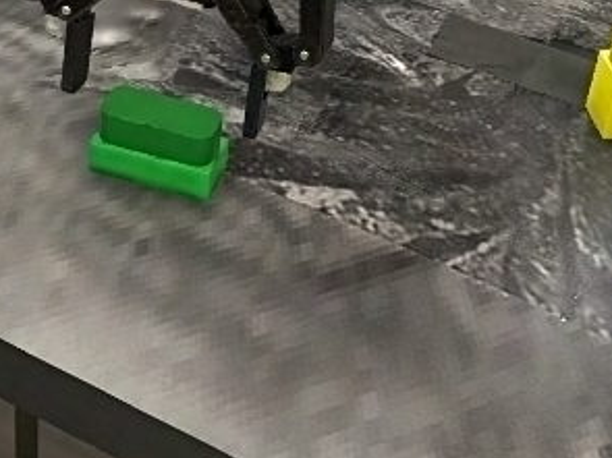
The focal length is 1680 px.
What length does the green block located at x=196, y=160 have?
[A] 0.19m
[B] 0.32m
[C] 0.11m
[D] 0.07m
[D] 0.07m
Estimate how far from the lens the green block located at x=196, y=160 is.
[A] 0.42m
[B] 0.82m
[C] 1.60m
[B] 0.82m
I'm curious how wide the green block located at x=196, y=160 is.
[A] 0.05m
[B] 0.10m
[A] 0.05m
